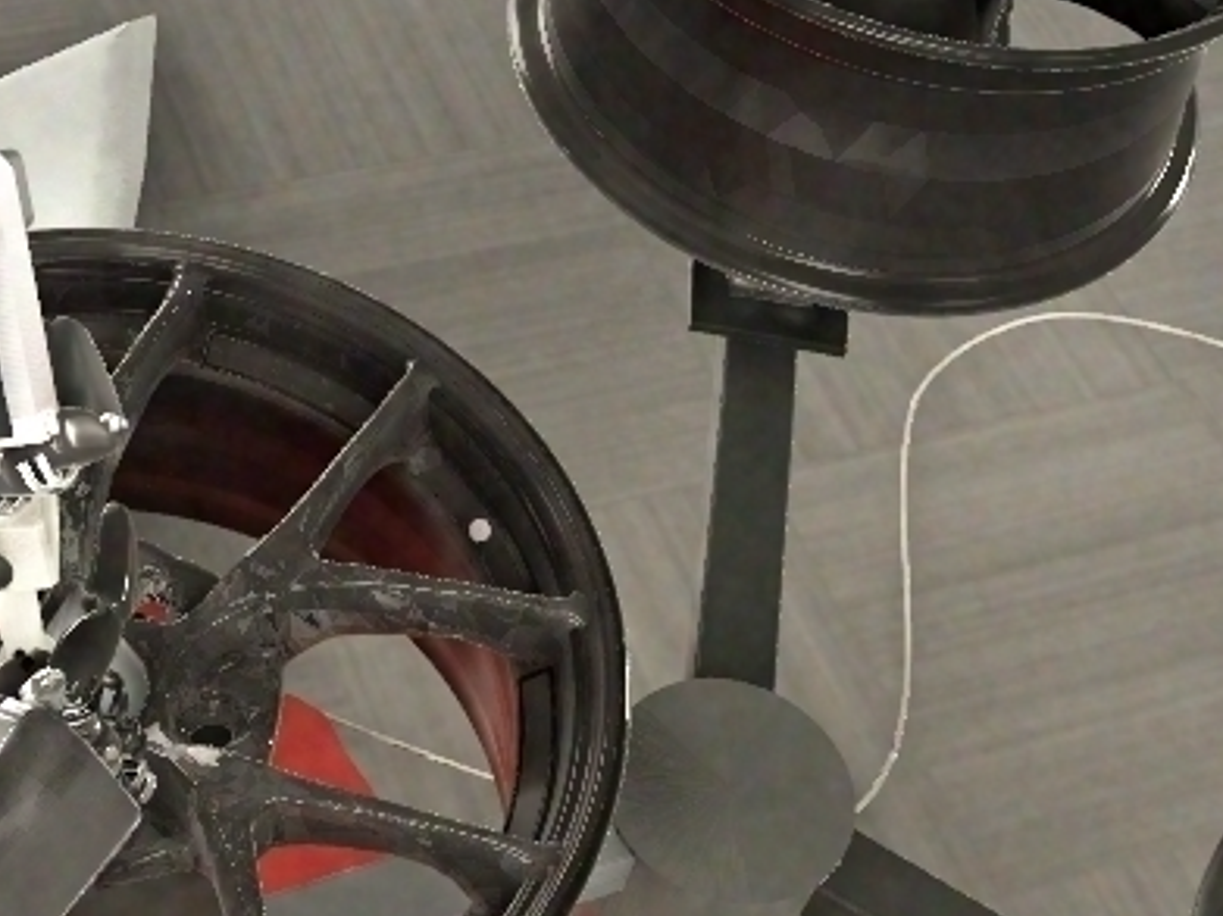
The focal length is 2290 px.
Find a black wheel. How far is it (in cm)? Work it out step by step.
Location: (761, 182)
Opposite edges: (526, 93), (1197, 93)
Size in the image = 1197 - 526 = 671 px
Physical size ≈ 39.2 cm
Distance from the camera = focal length · physical size / size in the image = 2290 · 39.2 / 671 = 133.8 cm
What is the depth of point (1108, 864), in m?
2.10
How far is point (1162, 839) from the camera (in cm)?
212.7
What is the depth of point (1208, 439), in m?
2.43
